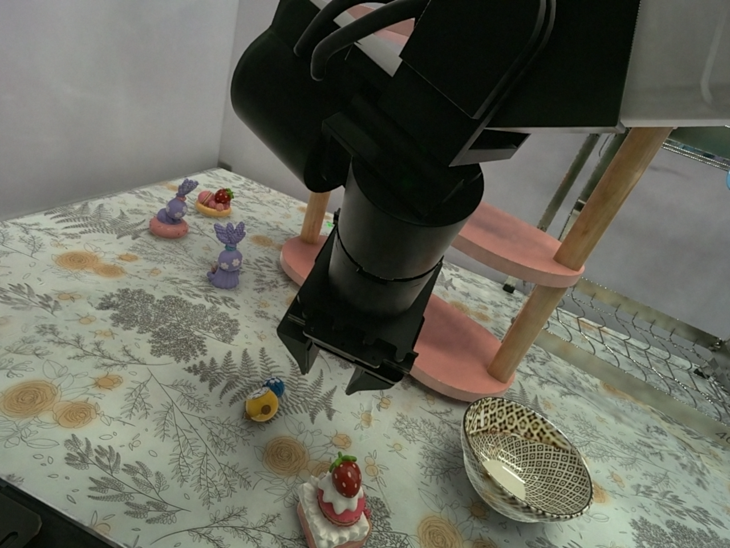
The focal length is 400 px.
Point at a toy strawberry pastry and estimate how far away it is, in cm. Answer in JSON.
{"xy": [218, 204], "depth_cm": 70.1}
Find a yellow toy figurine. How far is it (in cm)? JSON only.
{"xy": [260, 405], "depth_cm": 36.8}
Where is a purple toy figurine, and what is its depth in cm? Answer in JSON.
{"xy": [222, 277], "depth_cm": 53.6}
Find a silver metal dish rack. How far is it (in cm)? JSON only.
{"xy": [689, 413], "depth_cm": 53.0}
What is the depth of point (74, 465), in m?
0.301
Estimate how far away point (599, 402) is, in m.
0.586
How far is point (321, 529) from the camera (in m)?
0.281
